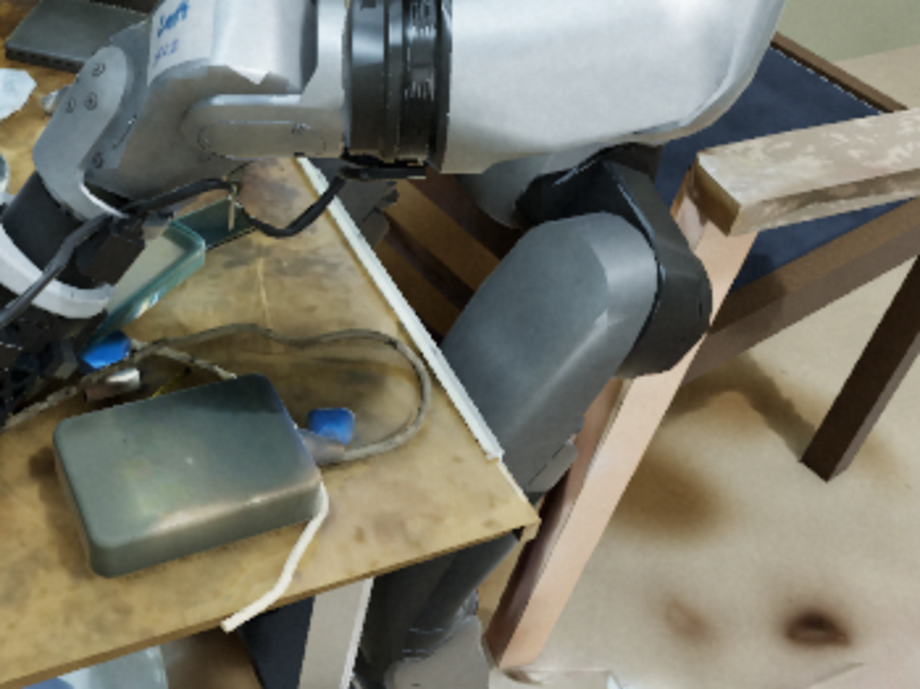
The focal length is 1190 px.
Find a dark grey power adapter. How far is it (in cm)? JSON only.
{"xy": [161, 477], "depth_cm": 50.2}
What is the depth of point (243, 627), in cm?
125.0
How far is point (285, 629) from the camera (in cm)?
125.2
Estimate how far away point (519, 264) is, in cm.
69.6
